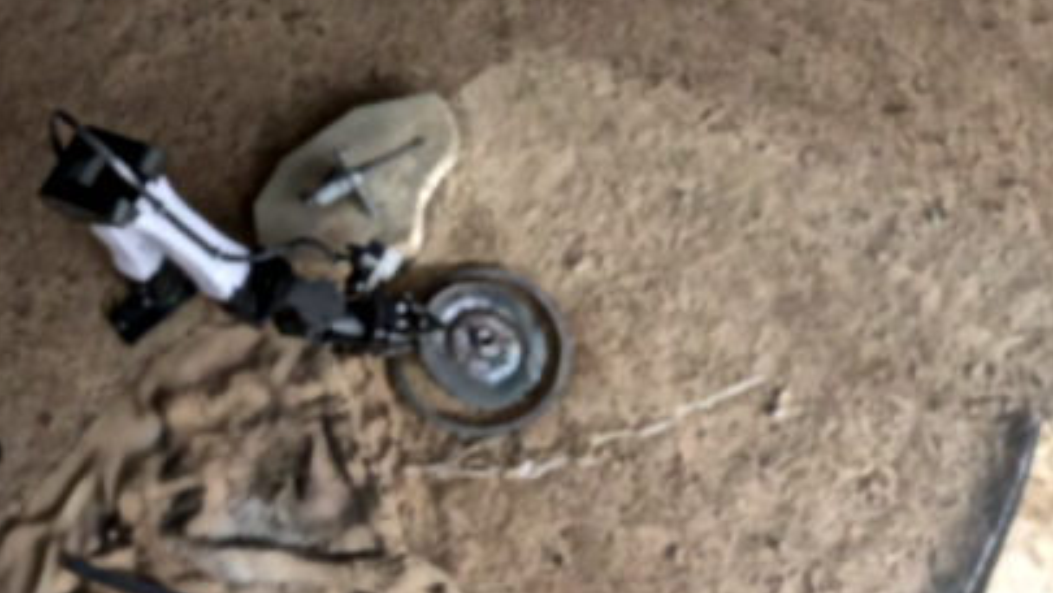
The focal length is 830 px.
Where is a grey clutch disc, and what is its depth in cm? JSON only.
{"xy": [453, 365], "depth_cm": 109.6}
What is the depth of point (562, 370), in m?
1.127
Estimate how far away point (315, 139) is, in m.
1.222
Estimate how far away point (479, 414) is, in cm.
111.9
